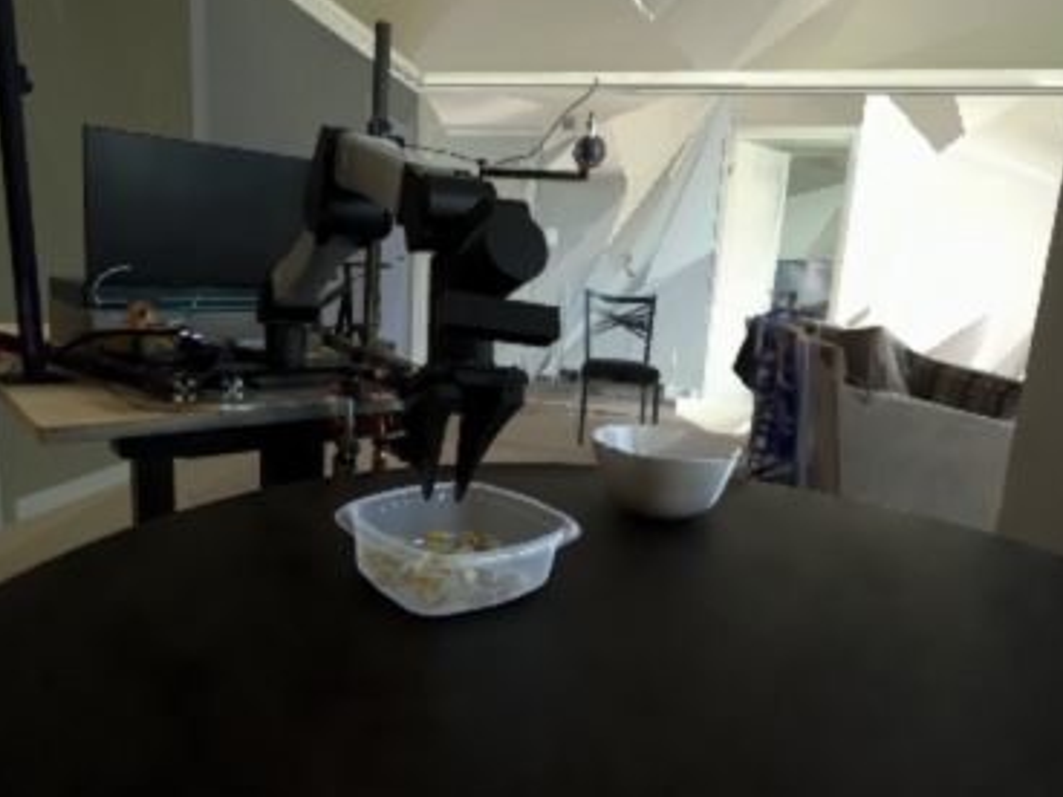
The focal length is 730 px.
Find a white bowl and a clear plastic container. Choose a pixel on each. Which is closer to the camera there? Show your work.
White bowl: at (680, 489), depth: about 75.1 cm
Clear plastic container: at (408, 515), depth: about 66.3 cm
Comparison: 66.3 < 75.1
Closer to the camera: clear plastic container
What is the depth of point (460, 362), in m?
0.563
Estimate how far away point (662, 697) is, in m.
0.461
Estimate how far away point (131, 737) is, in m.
0.394
